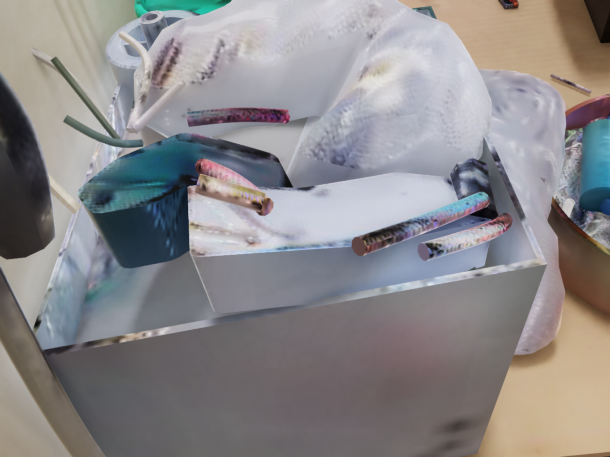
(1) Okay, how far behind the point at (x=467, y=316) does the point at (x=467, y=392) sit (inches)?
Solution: 1.5
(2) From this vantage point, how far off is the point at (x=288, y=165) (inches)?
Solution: 9.5
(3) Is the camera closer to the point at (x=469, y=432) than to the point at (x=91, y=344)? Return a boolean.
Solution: False
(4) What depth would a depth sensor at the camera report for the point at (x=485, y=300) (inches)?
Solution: 6.9
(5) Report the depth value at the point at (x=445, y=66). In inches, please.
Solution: 7.8
